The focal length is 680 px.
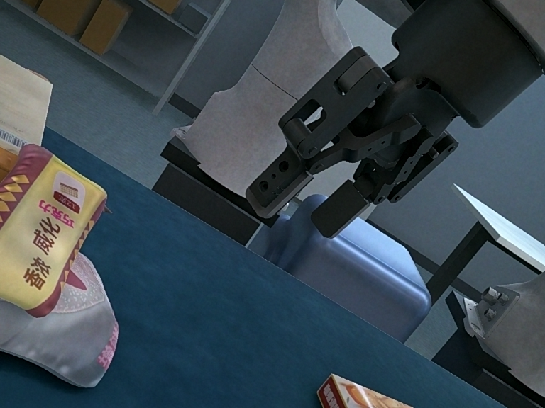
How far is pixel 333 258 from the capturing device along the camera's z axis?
91.1 cm

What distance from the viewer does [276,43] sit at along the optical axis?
83.2cm

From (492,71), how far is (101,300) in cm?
25.7

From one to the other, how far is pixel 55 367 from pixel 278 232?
0.688 metres

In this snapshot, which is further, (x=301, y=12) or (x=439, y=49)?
(x=301, y=12)

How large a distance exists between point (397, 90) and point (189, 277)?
31.5cm

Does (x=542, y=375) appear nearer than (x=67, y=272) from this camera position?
No

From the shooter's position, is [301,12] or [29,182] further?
[301,12]

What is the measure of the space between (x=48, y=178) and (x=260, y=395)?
0.741 feet

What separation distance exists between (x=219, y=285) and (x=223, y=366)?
0.417ft

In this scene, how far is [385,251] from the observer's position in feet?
3.273

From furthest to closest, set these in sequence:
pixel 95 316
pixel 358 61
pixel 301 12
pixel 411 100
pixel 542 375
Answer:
pixel 542 375
pixel 301 12
pixel 95 316
pixel 411 100
pixel 358 61

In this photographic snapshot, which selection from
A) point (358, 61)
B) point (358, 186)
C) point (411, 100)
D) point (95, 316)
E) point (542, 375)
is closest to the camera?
point (358, 61)

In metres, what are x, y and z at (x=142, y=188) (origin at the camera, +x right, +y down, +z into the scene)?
(-0.139, -0.017, 0.721)

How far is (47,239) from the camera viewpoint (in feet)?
1.262

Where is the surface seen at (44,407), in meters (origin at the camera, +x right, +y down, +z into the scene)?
(-0.124, 0.111, 0.367)

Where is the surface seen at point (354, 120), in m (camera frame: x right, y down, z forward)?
(0.046, -0.047, 0.380)

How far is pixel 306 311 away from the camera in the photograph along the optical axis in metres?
0.704

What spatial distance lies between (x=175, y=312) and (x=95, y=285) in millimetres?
138

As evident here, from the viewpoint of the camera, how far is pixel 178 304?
1.813ft

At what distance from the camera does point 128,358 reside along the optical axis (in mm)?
449

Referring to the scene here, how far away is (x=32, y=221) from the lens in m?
0.384

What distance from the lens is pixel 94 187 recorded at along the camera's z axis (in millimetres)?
447
